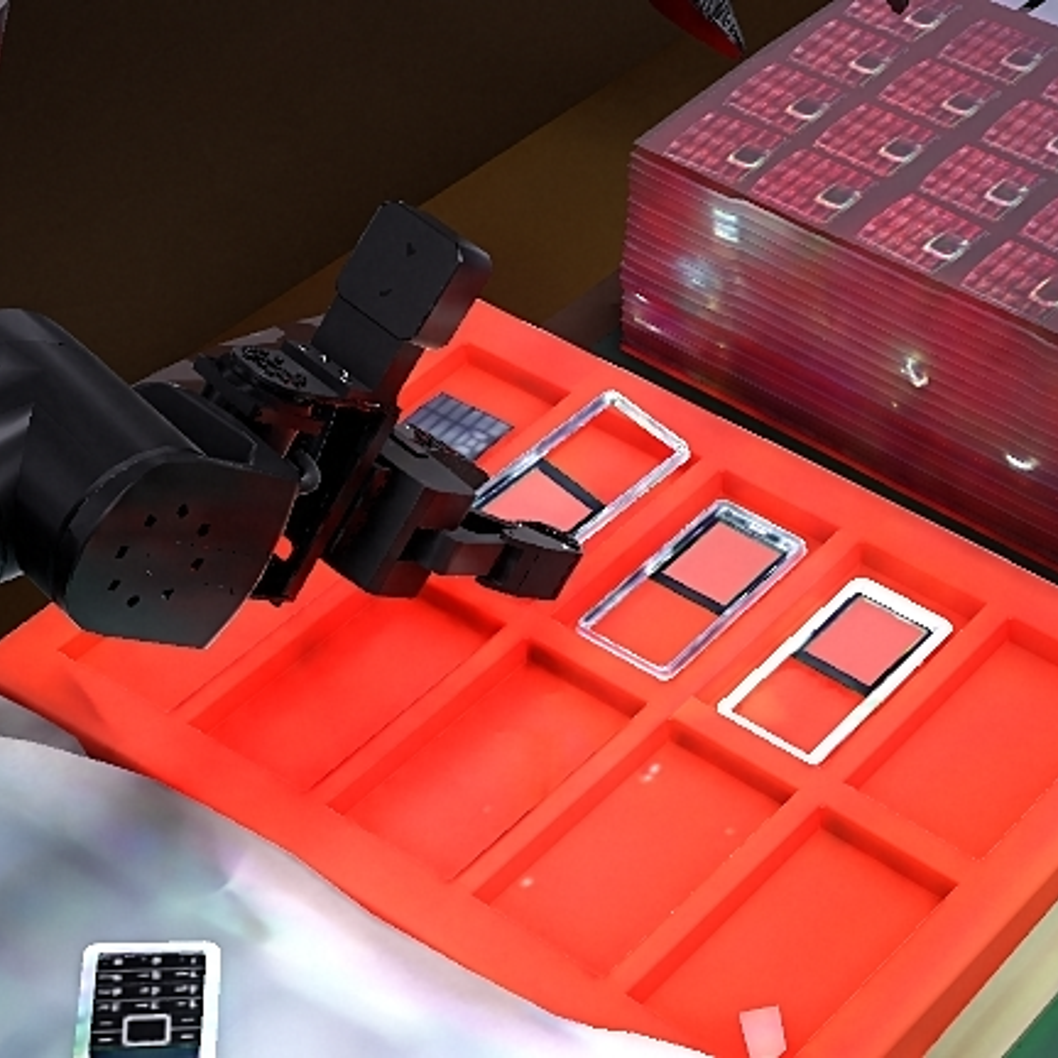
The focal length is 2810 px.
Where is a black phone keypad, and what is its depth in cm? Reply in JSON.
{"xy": [150, 1012], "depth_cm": 115.8}
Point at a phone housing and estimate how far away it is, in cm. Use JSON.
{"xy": [525, 491], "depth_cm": 136.3}
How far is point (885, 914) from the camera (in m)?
1.240
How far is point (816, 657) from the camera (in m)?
1.355
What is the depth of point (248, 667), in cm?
132.8
